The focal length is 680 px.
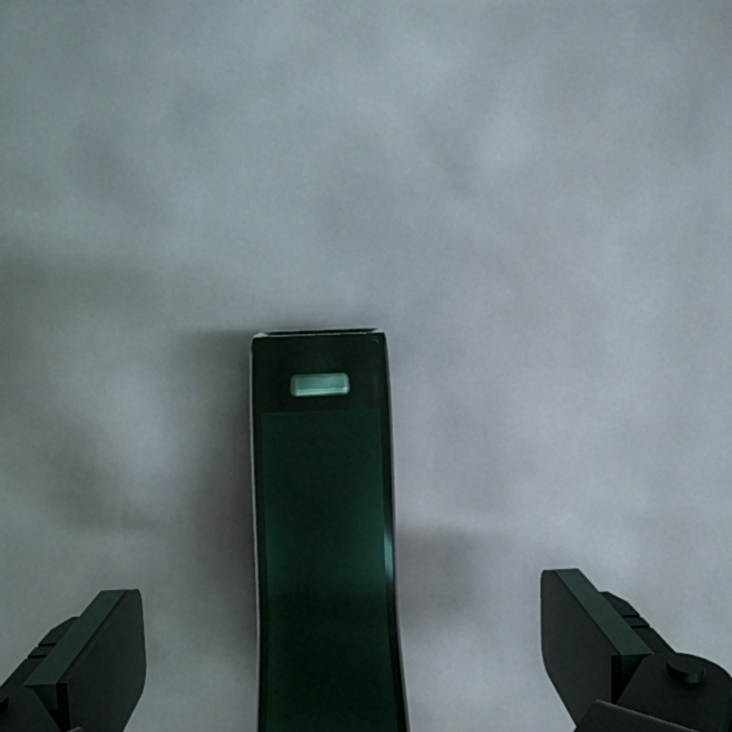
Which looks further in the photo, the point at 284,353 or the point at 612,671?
the point at 284,353

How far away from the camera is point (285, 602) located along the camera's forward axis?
11.9 centimetres

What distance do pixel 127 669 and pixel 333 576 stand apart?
0.045 m

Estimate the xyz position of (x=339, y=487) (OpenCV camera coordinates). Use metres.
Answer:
(-0.005, 0.022, 0.122)

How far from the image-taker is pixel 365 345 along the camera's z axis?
125 mm

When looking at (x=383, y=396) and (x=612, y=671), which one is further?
(x=383, y=396)

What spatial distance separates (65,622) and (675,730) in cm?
10.7

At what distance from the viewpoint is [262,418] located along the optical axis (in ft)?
0.405

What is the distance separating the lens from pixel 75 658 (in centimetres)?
10.9

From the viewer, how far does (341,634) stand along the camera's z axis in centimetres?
11.9

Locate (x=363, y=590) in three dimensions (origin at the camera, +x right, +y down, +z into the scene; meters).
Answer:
(0.000, 0.039, 0.120)

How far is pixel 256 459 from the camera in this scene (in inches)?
4.83

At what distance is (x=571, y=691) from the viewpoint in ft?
0.408

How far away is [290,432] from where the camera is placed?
123 millimetres
